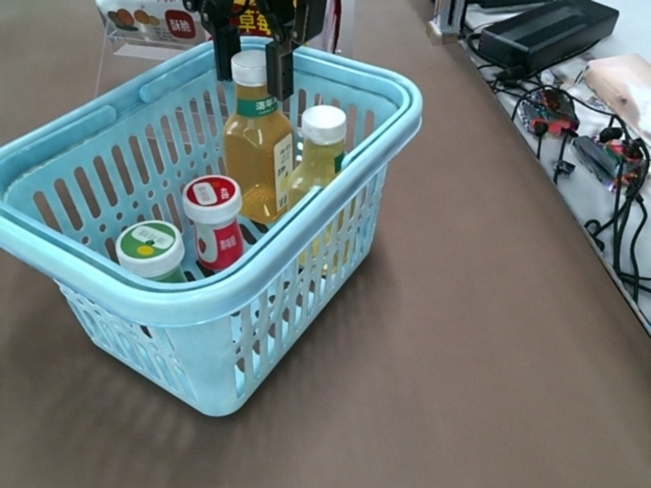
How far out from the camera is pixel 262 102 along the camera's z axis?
1.611 feet

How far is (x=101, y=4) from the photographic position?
703mm

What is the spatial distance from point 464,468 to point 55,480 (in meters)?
0.306

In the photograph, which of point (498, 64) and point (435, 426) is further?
point (498, 64)

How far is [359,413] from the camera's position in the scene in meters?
0.448

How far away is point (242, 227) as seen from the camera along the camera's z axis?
615mm

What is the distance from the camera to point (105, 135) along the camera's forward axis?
0.452 meters

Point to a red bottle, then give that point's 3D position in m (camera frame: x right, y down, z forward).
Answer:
(223, 206), at (-0.094, -0.035, 0.504)

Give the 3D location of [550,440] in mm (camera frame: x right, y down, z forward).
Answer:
(178, 156, 432)

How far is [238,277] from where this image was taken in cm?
30.3

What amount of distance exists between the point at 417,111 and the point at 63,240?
10.96 inches

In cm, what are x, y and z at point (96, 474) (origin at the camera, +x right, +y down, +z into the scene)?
(-17.1, 17.2, 40.8)

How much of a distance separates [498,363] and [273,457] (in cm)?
21.2

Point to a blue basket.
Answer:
[196,315]

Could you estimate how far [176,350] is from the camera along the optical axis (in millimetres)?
366

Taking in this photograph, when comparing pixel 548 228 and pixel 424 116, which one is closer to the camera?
pixel 548 228

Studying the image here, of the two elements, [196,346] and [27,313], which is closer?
[196,346]

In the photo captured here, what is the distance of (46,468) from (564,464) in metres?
0.393

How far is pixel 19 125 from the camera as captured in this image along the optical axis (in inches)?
30.16
